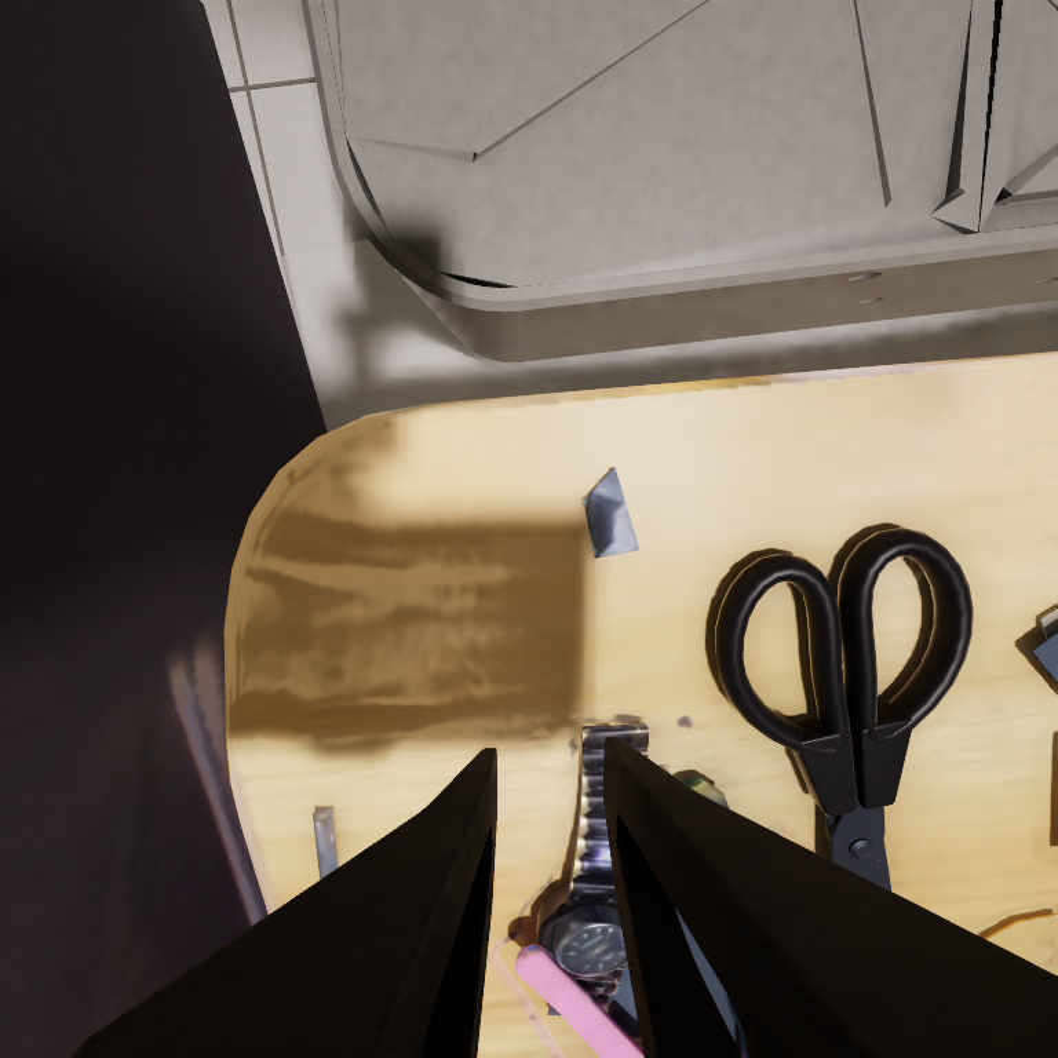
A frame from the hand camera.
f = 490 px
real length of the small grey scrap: 2.0 centimetres
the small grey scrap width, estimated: 1.1 centimetres
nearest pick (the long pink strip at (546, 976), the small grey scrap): the small grey scrap
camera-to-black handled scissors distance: 13.7 centimetres
